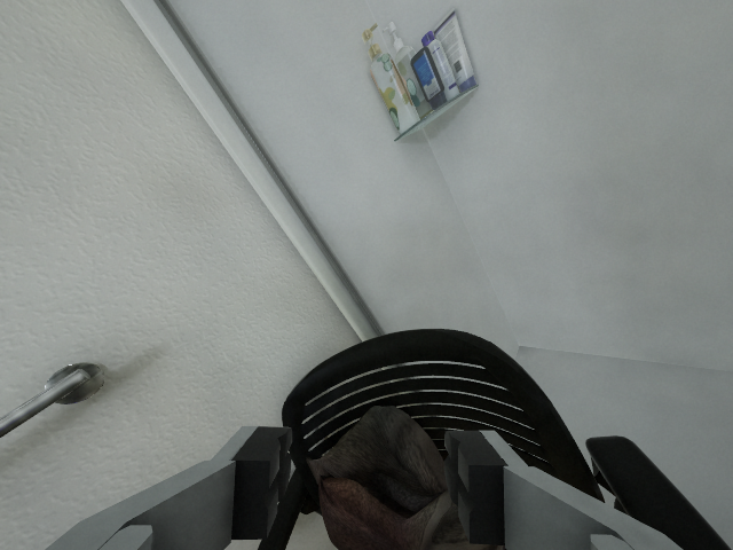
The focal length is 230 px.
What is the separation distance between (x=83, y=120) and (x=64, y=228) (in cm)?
17.8

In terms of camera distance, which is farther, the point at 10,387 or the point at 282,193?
the point at 282,193

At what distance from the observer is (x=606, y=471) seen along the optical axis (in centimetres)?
26.2

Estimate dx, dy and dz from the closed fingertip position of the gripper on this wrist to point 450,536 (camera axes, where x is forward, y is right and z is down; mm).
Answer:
(261, 121, 321)

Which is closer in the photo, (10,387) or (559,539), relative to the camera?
(559,539)

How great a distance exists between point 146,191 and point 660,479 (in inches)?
31.01

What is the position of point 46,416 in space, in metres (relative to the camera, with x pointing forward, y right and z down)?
(0.321, -0.442, 0.195)

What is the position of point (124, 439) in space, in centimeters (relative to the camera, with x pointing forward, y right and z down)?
(36.3, -37.8, 25.6)

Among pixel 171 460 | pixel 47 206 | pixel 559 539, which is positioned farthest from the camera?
pixel 171 460

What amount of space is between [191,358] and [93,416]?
5.19 inches

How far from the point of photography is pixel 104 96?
0.389 m

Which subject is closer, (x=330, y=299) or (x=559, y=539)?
(x=559, y=539)

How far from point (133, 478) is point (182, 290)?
298 millimetres

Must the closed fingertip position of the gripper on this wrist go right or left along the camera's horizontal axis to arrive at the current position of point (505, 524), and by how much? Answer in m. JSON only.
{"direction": "right", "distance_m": 0.032}

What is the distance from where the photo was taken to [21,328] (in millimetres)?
316

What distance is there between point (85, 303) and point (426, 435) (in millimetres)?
584

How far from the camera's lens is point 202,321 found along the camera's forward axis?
438 mm

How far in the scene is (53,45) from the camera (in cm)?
36.0

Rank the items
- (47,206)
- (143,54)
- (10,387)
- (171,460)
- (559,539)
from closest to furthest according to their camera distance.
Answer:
(559,539) → (10,387) → (47,206) → (171,460) → (143,54)

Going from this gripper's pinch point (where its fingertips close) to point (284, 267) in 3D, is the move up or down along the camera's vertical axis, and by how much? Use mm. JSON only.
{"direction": "up", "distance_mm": 73}

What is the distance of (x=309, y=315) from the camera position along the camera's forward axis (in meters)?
0.568

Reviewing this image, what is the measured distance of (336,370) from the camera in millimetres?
445

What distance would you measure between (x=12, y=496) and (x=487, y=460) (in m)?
0.593

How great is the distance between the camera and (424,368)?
38.7cm

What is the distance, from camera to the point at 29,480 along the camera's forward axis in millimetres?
308

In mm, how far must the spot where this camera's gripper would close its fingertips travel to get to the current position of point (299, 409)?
442

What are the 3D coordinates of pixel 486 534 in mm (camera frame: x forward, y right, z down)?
(55, 28, 61)
